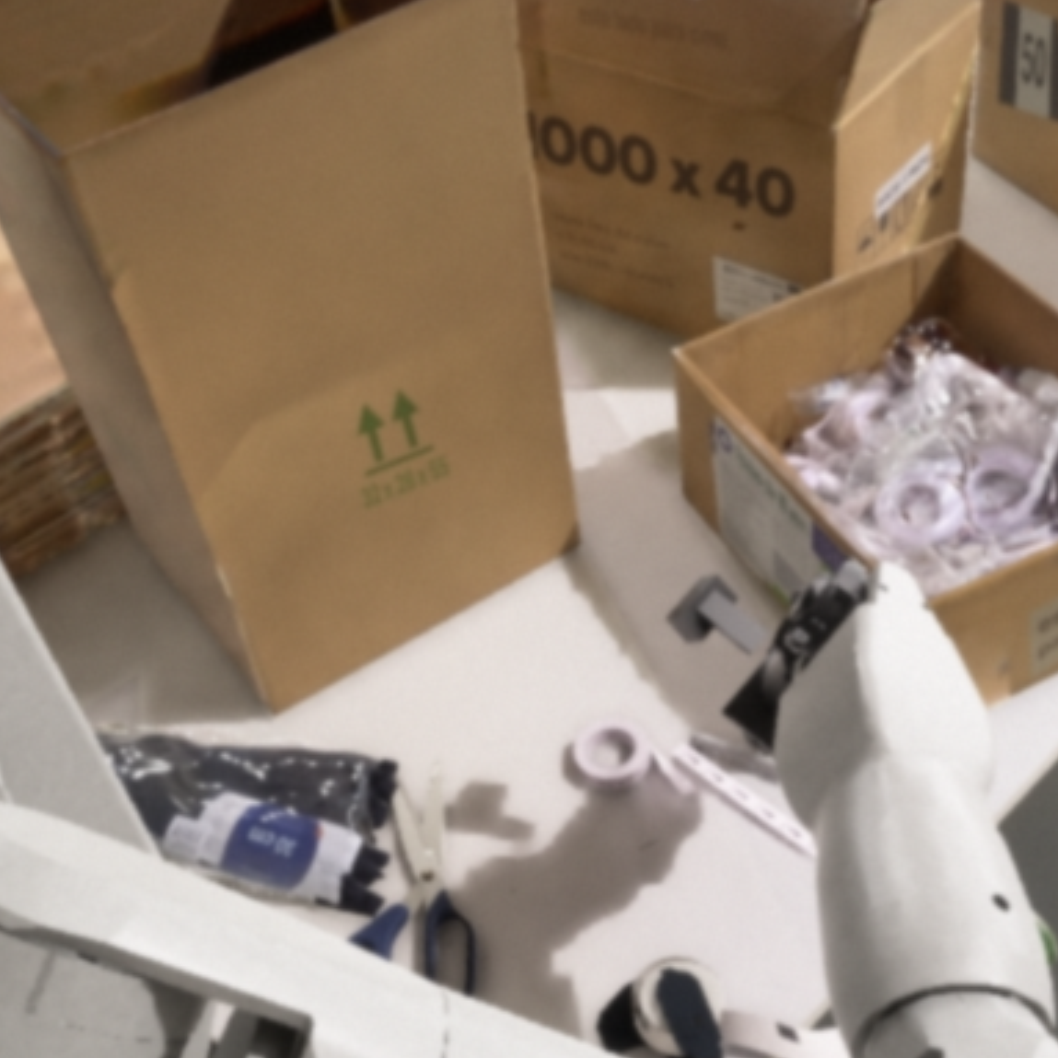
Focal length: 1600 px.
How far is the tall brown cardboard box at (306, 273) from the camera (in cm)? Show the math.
Real span ≈ 42.4 cm
Endpoints: (66, 377), (535, 174)
Span in pixels = √((535 − 66)² + (377 − 174)²) = 511 px
Depth = focal length × real span ÷ span in pixels = 1600 × 42.4 ÷ 511 = 132.8 cm
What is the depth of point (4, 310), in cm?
155.5
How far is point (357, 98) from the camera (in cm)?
107.3
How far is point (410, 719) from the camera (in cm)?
137.7
